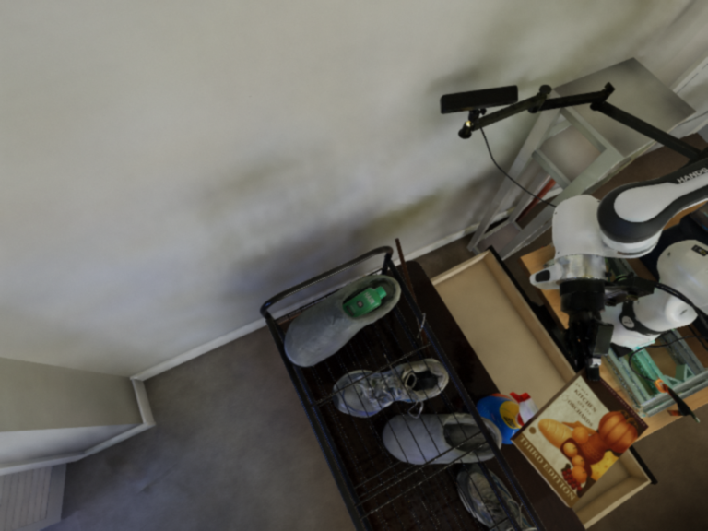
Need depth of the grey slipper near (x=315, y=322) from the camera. 72.9 centimetres
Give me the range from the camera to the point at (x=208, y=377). 180.4 centimetres
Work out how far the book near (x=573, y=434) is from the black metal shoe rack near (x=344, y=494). 41.6 centimetres
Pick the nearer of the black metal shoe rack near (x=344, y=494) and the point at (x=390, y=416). the black metal shoe rack near (x=344, y=494)
